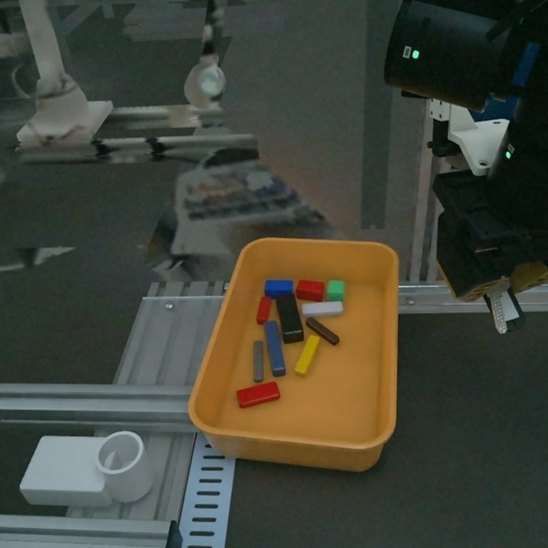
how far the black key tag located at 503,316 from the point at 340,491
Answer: 0.19 metres
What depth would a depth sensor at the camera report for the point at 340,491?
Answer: 0.46 metres
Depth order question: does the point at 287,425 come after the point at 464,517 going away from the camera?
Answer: yes
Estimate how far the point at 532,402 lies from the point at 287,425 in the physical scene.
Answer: 0.22 metres
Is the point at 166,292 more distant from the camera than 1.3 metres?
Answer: no
